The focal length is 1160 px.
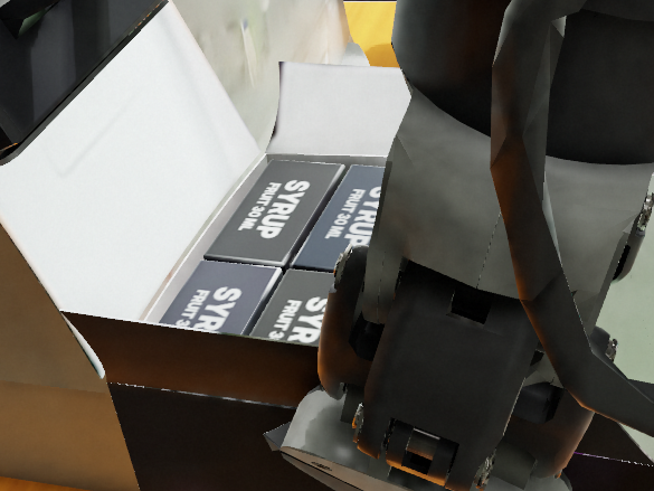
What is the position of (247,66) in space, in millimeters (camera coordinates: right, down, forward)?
(-44, -99, 638)

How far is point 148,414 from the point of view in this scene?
291mm

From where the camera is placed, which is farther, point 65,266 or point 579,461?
point 65,266

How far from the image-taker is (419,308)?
0.617ft

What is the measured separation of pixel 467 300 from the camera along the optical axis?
0.19m

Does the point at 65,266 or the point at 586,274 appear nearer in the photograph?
the point at 586,274

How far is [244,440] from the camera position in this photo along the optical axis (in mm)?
284

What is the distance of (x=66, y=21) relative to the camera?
20.0cm

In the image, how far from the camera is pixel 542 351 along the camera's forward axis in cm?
20.0

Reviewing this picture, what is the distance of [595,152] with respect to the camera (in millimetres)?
171

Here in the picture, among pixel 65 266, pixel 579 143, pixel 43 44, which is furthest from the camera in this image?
pixel 65 266

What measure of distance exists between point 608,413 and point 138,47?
0.22 metres

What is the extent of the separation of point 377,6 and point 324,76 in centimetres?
75.1

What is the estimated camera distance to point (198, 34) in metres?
0.58

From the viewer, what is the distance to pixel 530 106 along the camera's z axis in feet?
0.38

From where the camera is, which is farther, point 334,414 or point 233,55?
point 233,55

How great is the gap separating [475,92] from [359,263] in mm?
43

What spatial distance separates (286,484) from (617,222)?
0.15m

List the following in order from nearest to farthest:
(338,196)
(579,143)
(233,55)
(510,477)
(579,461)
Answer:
1. (579,143)
2. (510,477)
3. (579,461)
4. (338,196)
5. (233,55)

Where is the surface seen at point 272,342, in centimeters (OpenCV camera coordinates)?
(-1.2, 2.1, 25.5)

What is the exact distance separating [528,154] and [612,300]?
24.9 centimetres

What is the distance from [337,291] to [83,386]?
15.82 inches

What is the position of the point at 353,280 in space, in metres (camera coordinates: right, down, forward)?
(0.005, 0.006, 0.202)
